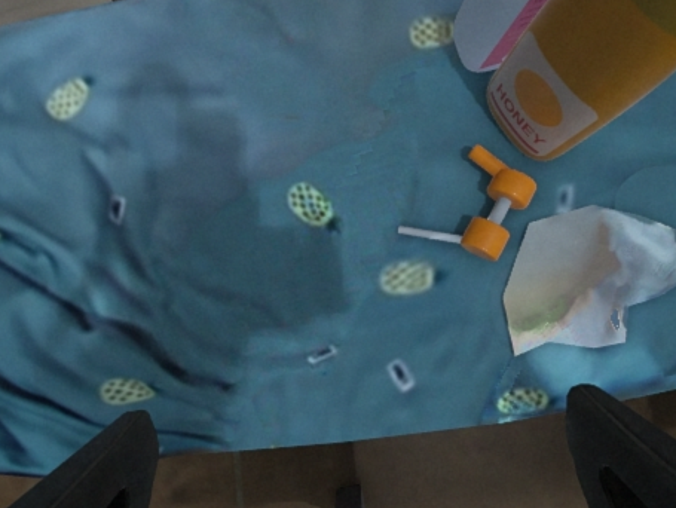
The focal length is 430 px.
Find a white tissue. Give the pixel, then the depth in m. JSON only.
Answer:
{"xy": [599, 268], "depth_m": 0.337}

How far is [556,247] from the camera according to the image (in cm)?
33.9

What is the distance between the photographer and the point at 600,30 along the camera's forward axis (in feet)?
0.673

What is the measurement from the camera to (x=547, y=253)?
339 millimetres

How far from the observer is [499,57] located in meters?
0.326

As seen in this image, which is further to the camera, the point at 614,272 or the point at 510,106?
the point at 614,272

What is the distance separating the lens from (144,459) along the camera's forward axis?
98 mm

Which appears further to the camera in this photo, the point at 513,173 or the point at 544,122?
the point at 513,173

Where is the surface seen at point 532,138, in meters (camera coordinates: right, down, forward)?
(0.145, -0.087, 0.315)

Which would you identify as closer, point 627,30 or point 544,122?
point 627,30

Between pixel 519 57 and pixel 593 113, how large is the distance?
61 millimetres

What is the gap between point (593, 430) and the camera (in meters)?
0.089

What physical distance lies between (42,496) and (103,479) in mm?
10

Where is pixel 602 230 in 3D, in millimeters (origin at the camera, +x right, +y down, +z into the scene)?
(207, -20, 338)

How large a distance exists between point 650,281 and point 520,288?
97mm

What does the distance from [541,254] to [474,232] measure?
6.4 centimetres

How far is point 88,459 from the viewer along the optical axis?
3.22 inches

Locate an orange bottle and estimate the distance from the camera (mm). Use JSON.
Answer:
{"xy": [600, 24], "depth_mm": 203}

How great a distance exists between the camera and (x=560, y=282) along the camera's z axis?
1.103 ft
